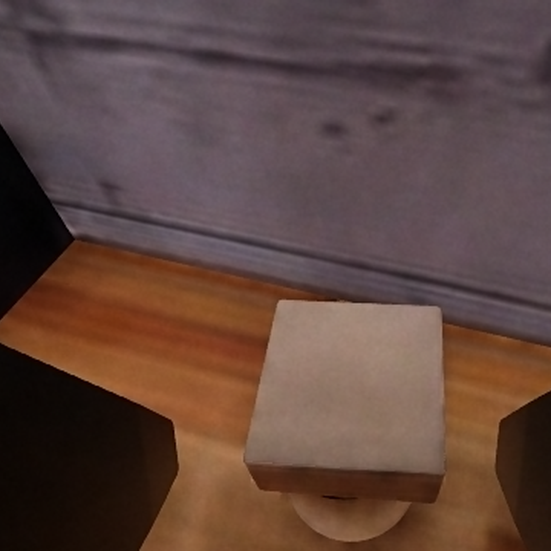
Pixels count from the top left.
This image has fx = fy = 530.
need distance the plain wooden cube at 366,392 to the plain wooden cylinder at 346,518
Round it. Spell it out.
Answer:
three centimetres
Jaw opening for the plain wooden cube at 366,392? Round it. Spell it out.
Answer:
three centimetres
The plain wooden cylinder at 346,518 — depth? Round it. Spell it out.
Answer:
nine centimetres
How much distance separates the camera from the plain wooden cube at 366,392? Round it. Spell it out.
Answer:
eight centimetres
